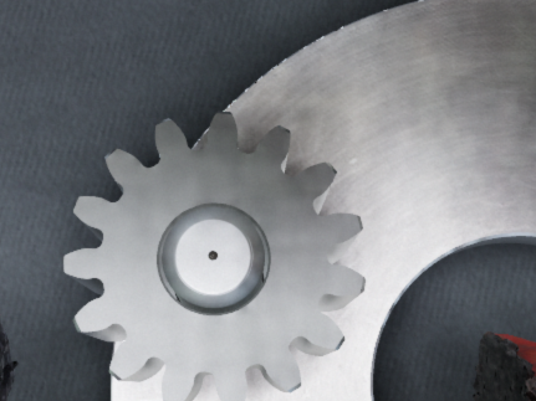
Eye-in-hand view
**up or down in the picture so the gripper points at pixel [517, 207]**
Up

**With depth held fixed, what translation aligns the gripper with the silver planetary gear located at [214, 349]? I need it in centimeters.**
Left by 0.5 centimetres, up by 0.2 centimetres

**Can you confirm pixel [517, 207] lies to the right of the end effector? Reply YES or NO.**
YES

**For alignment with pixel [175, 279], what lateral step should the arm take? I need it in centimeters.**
Left by 1.0 centimetres

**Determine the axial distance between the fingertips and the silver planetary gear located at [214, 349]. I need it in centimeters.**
0.5 centimetres

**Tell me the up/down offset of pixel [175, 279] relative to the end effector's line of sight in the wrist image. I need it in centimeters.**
Up by 1.0 centimetres

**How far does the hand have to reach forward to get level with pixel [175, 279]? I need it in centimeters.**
1.0 centimetres

